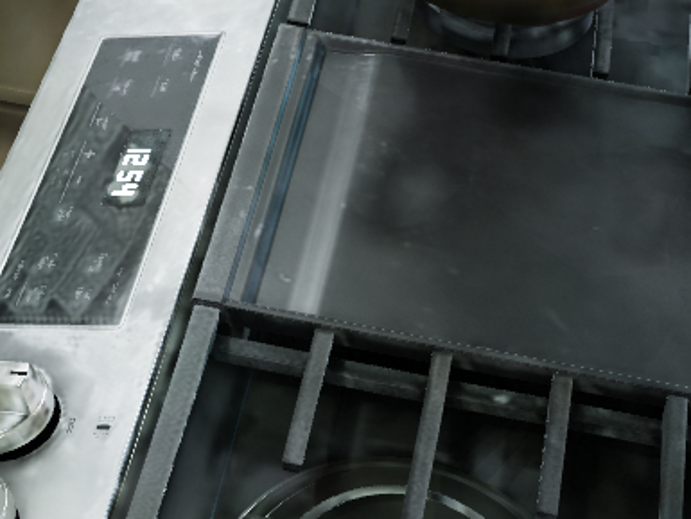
**The griddle plate @ x=632, y=209 is how far from pixel x=600, y=178 in centimeters?**
2.8 centimeters.

**Find the distance between pixel x=498, y=178 and the camera. Measure in centimeters.**
92.3 centimeters.

**Is the griddle plate @ x=632, y=209 nearer than 47 centimeters to the camera or not?**
No.

**How far is pixel x=498, y=178 from pixel x=33, y=176 in centimeters?**
26.6 centimeters.

**the depth at pixel x=463, y=158 in centimeters?**
93.2 centimeters.

**What depth does the camera see pixel x=33, y=176 at in centimeters?**
95.0 centimeters.

**From pixel x=569, y=130, how far is pixel x=620, y=455 in centimeters?**
20.2 centimeters.

**how far away is pixel x=620, y=455 from the camera in this shot
Measure in centimeters.**
85.5 centimeters.

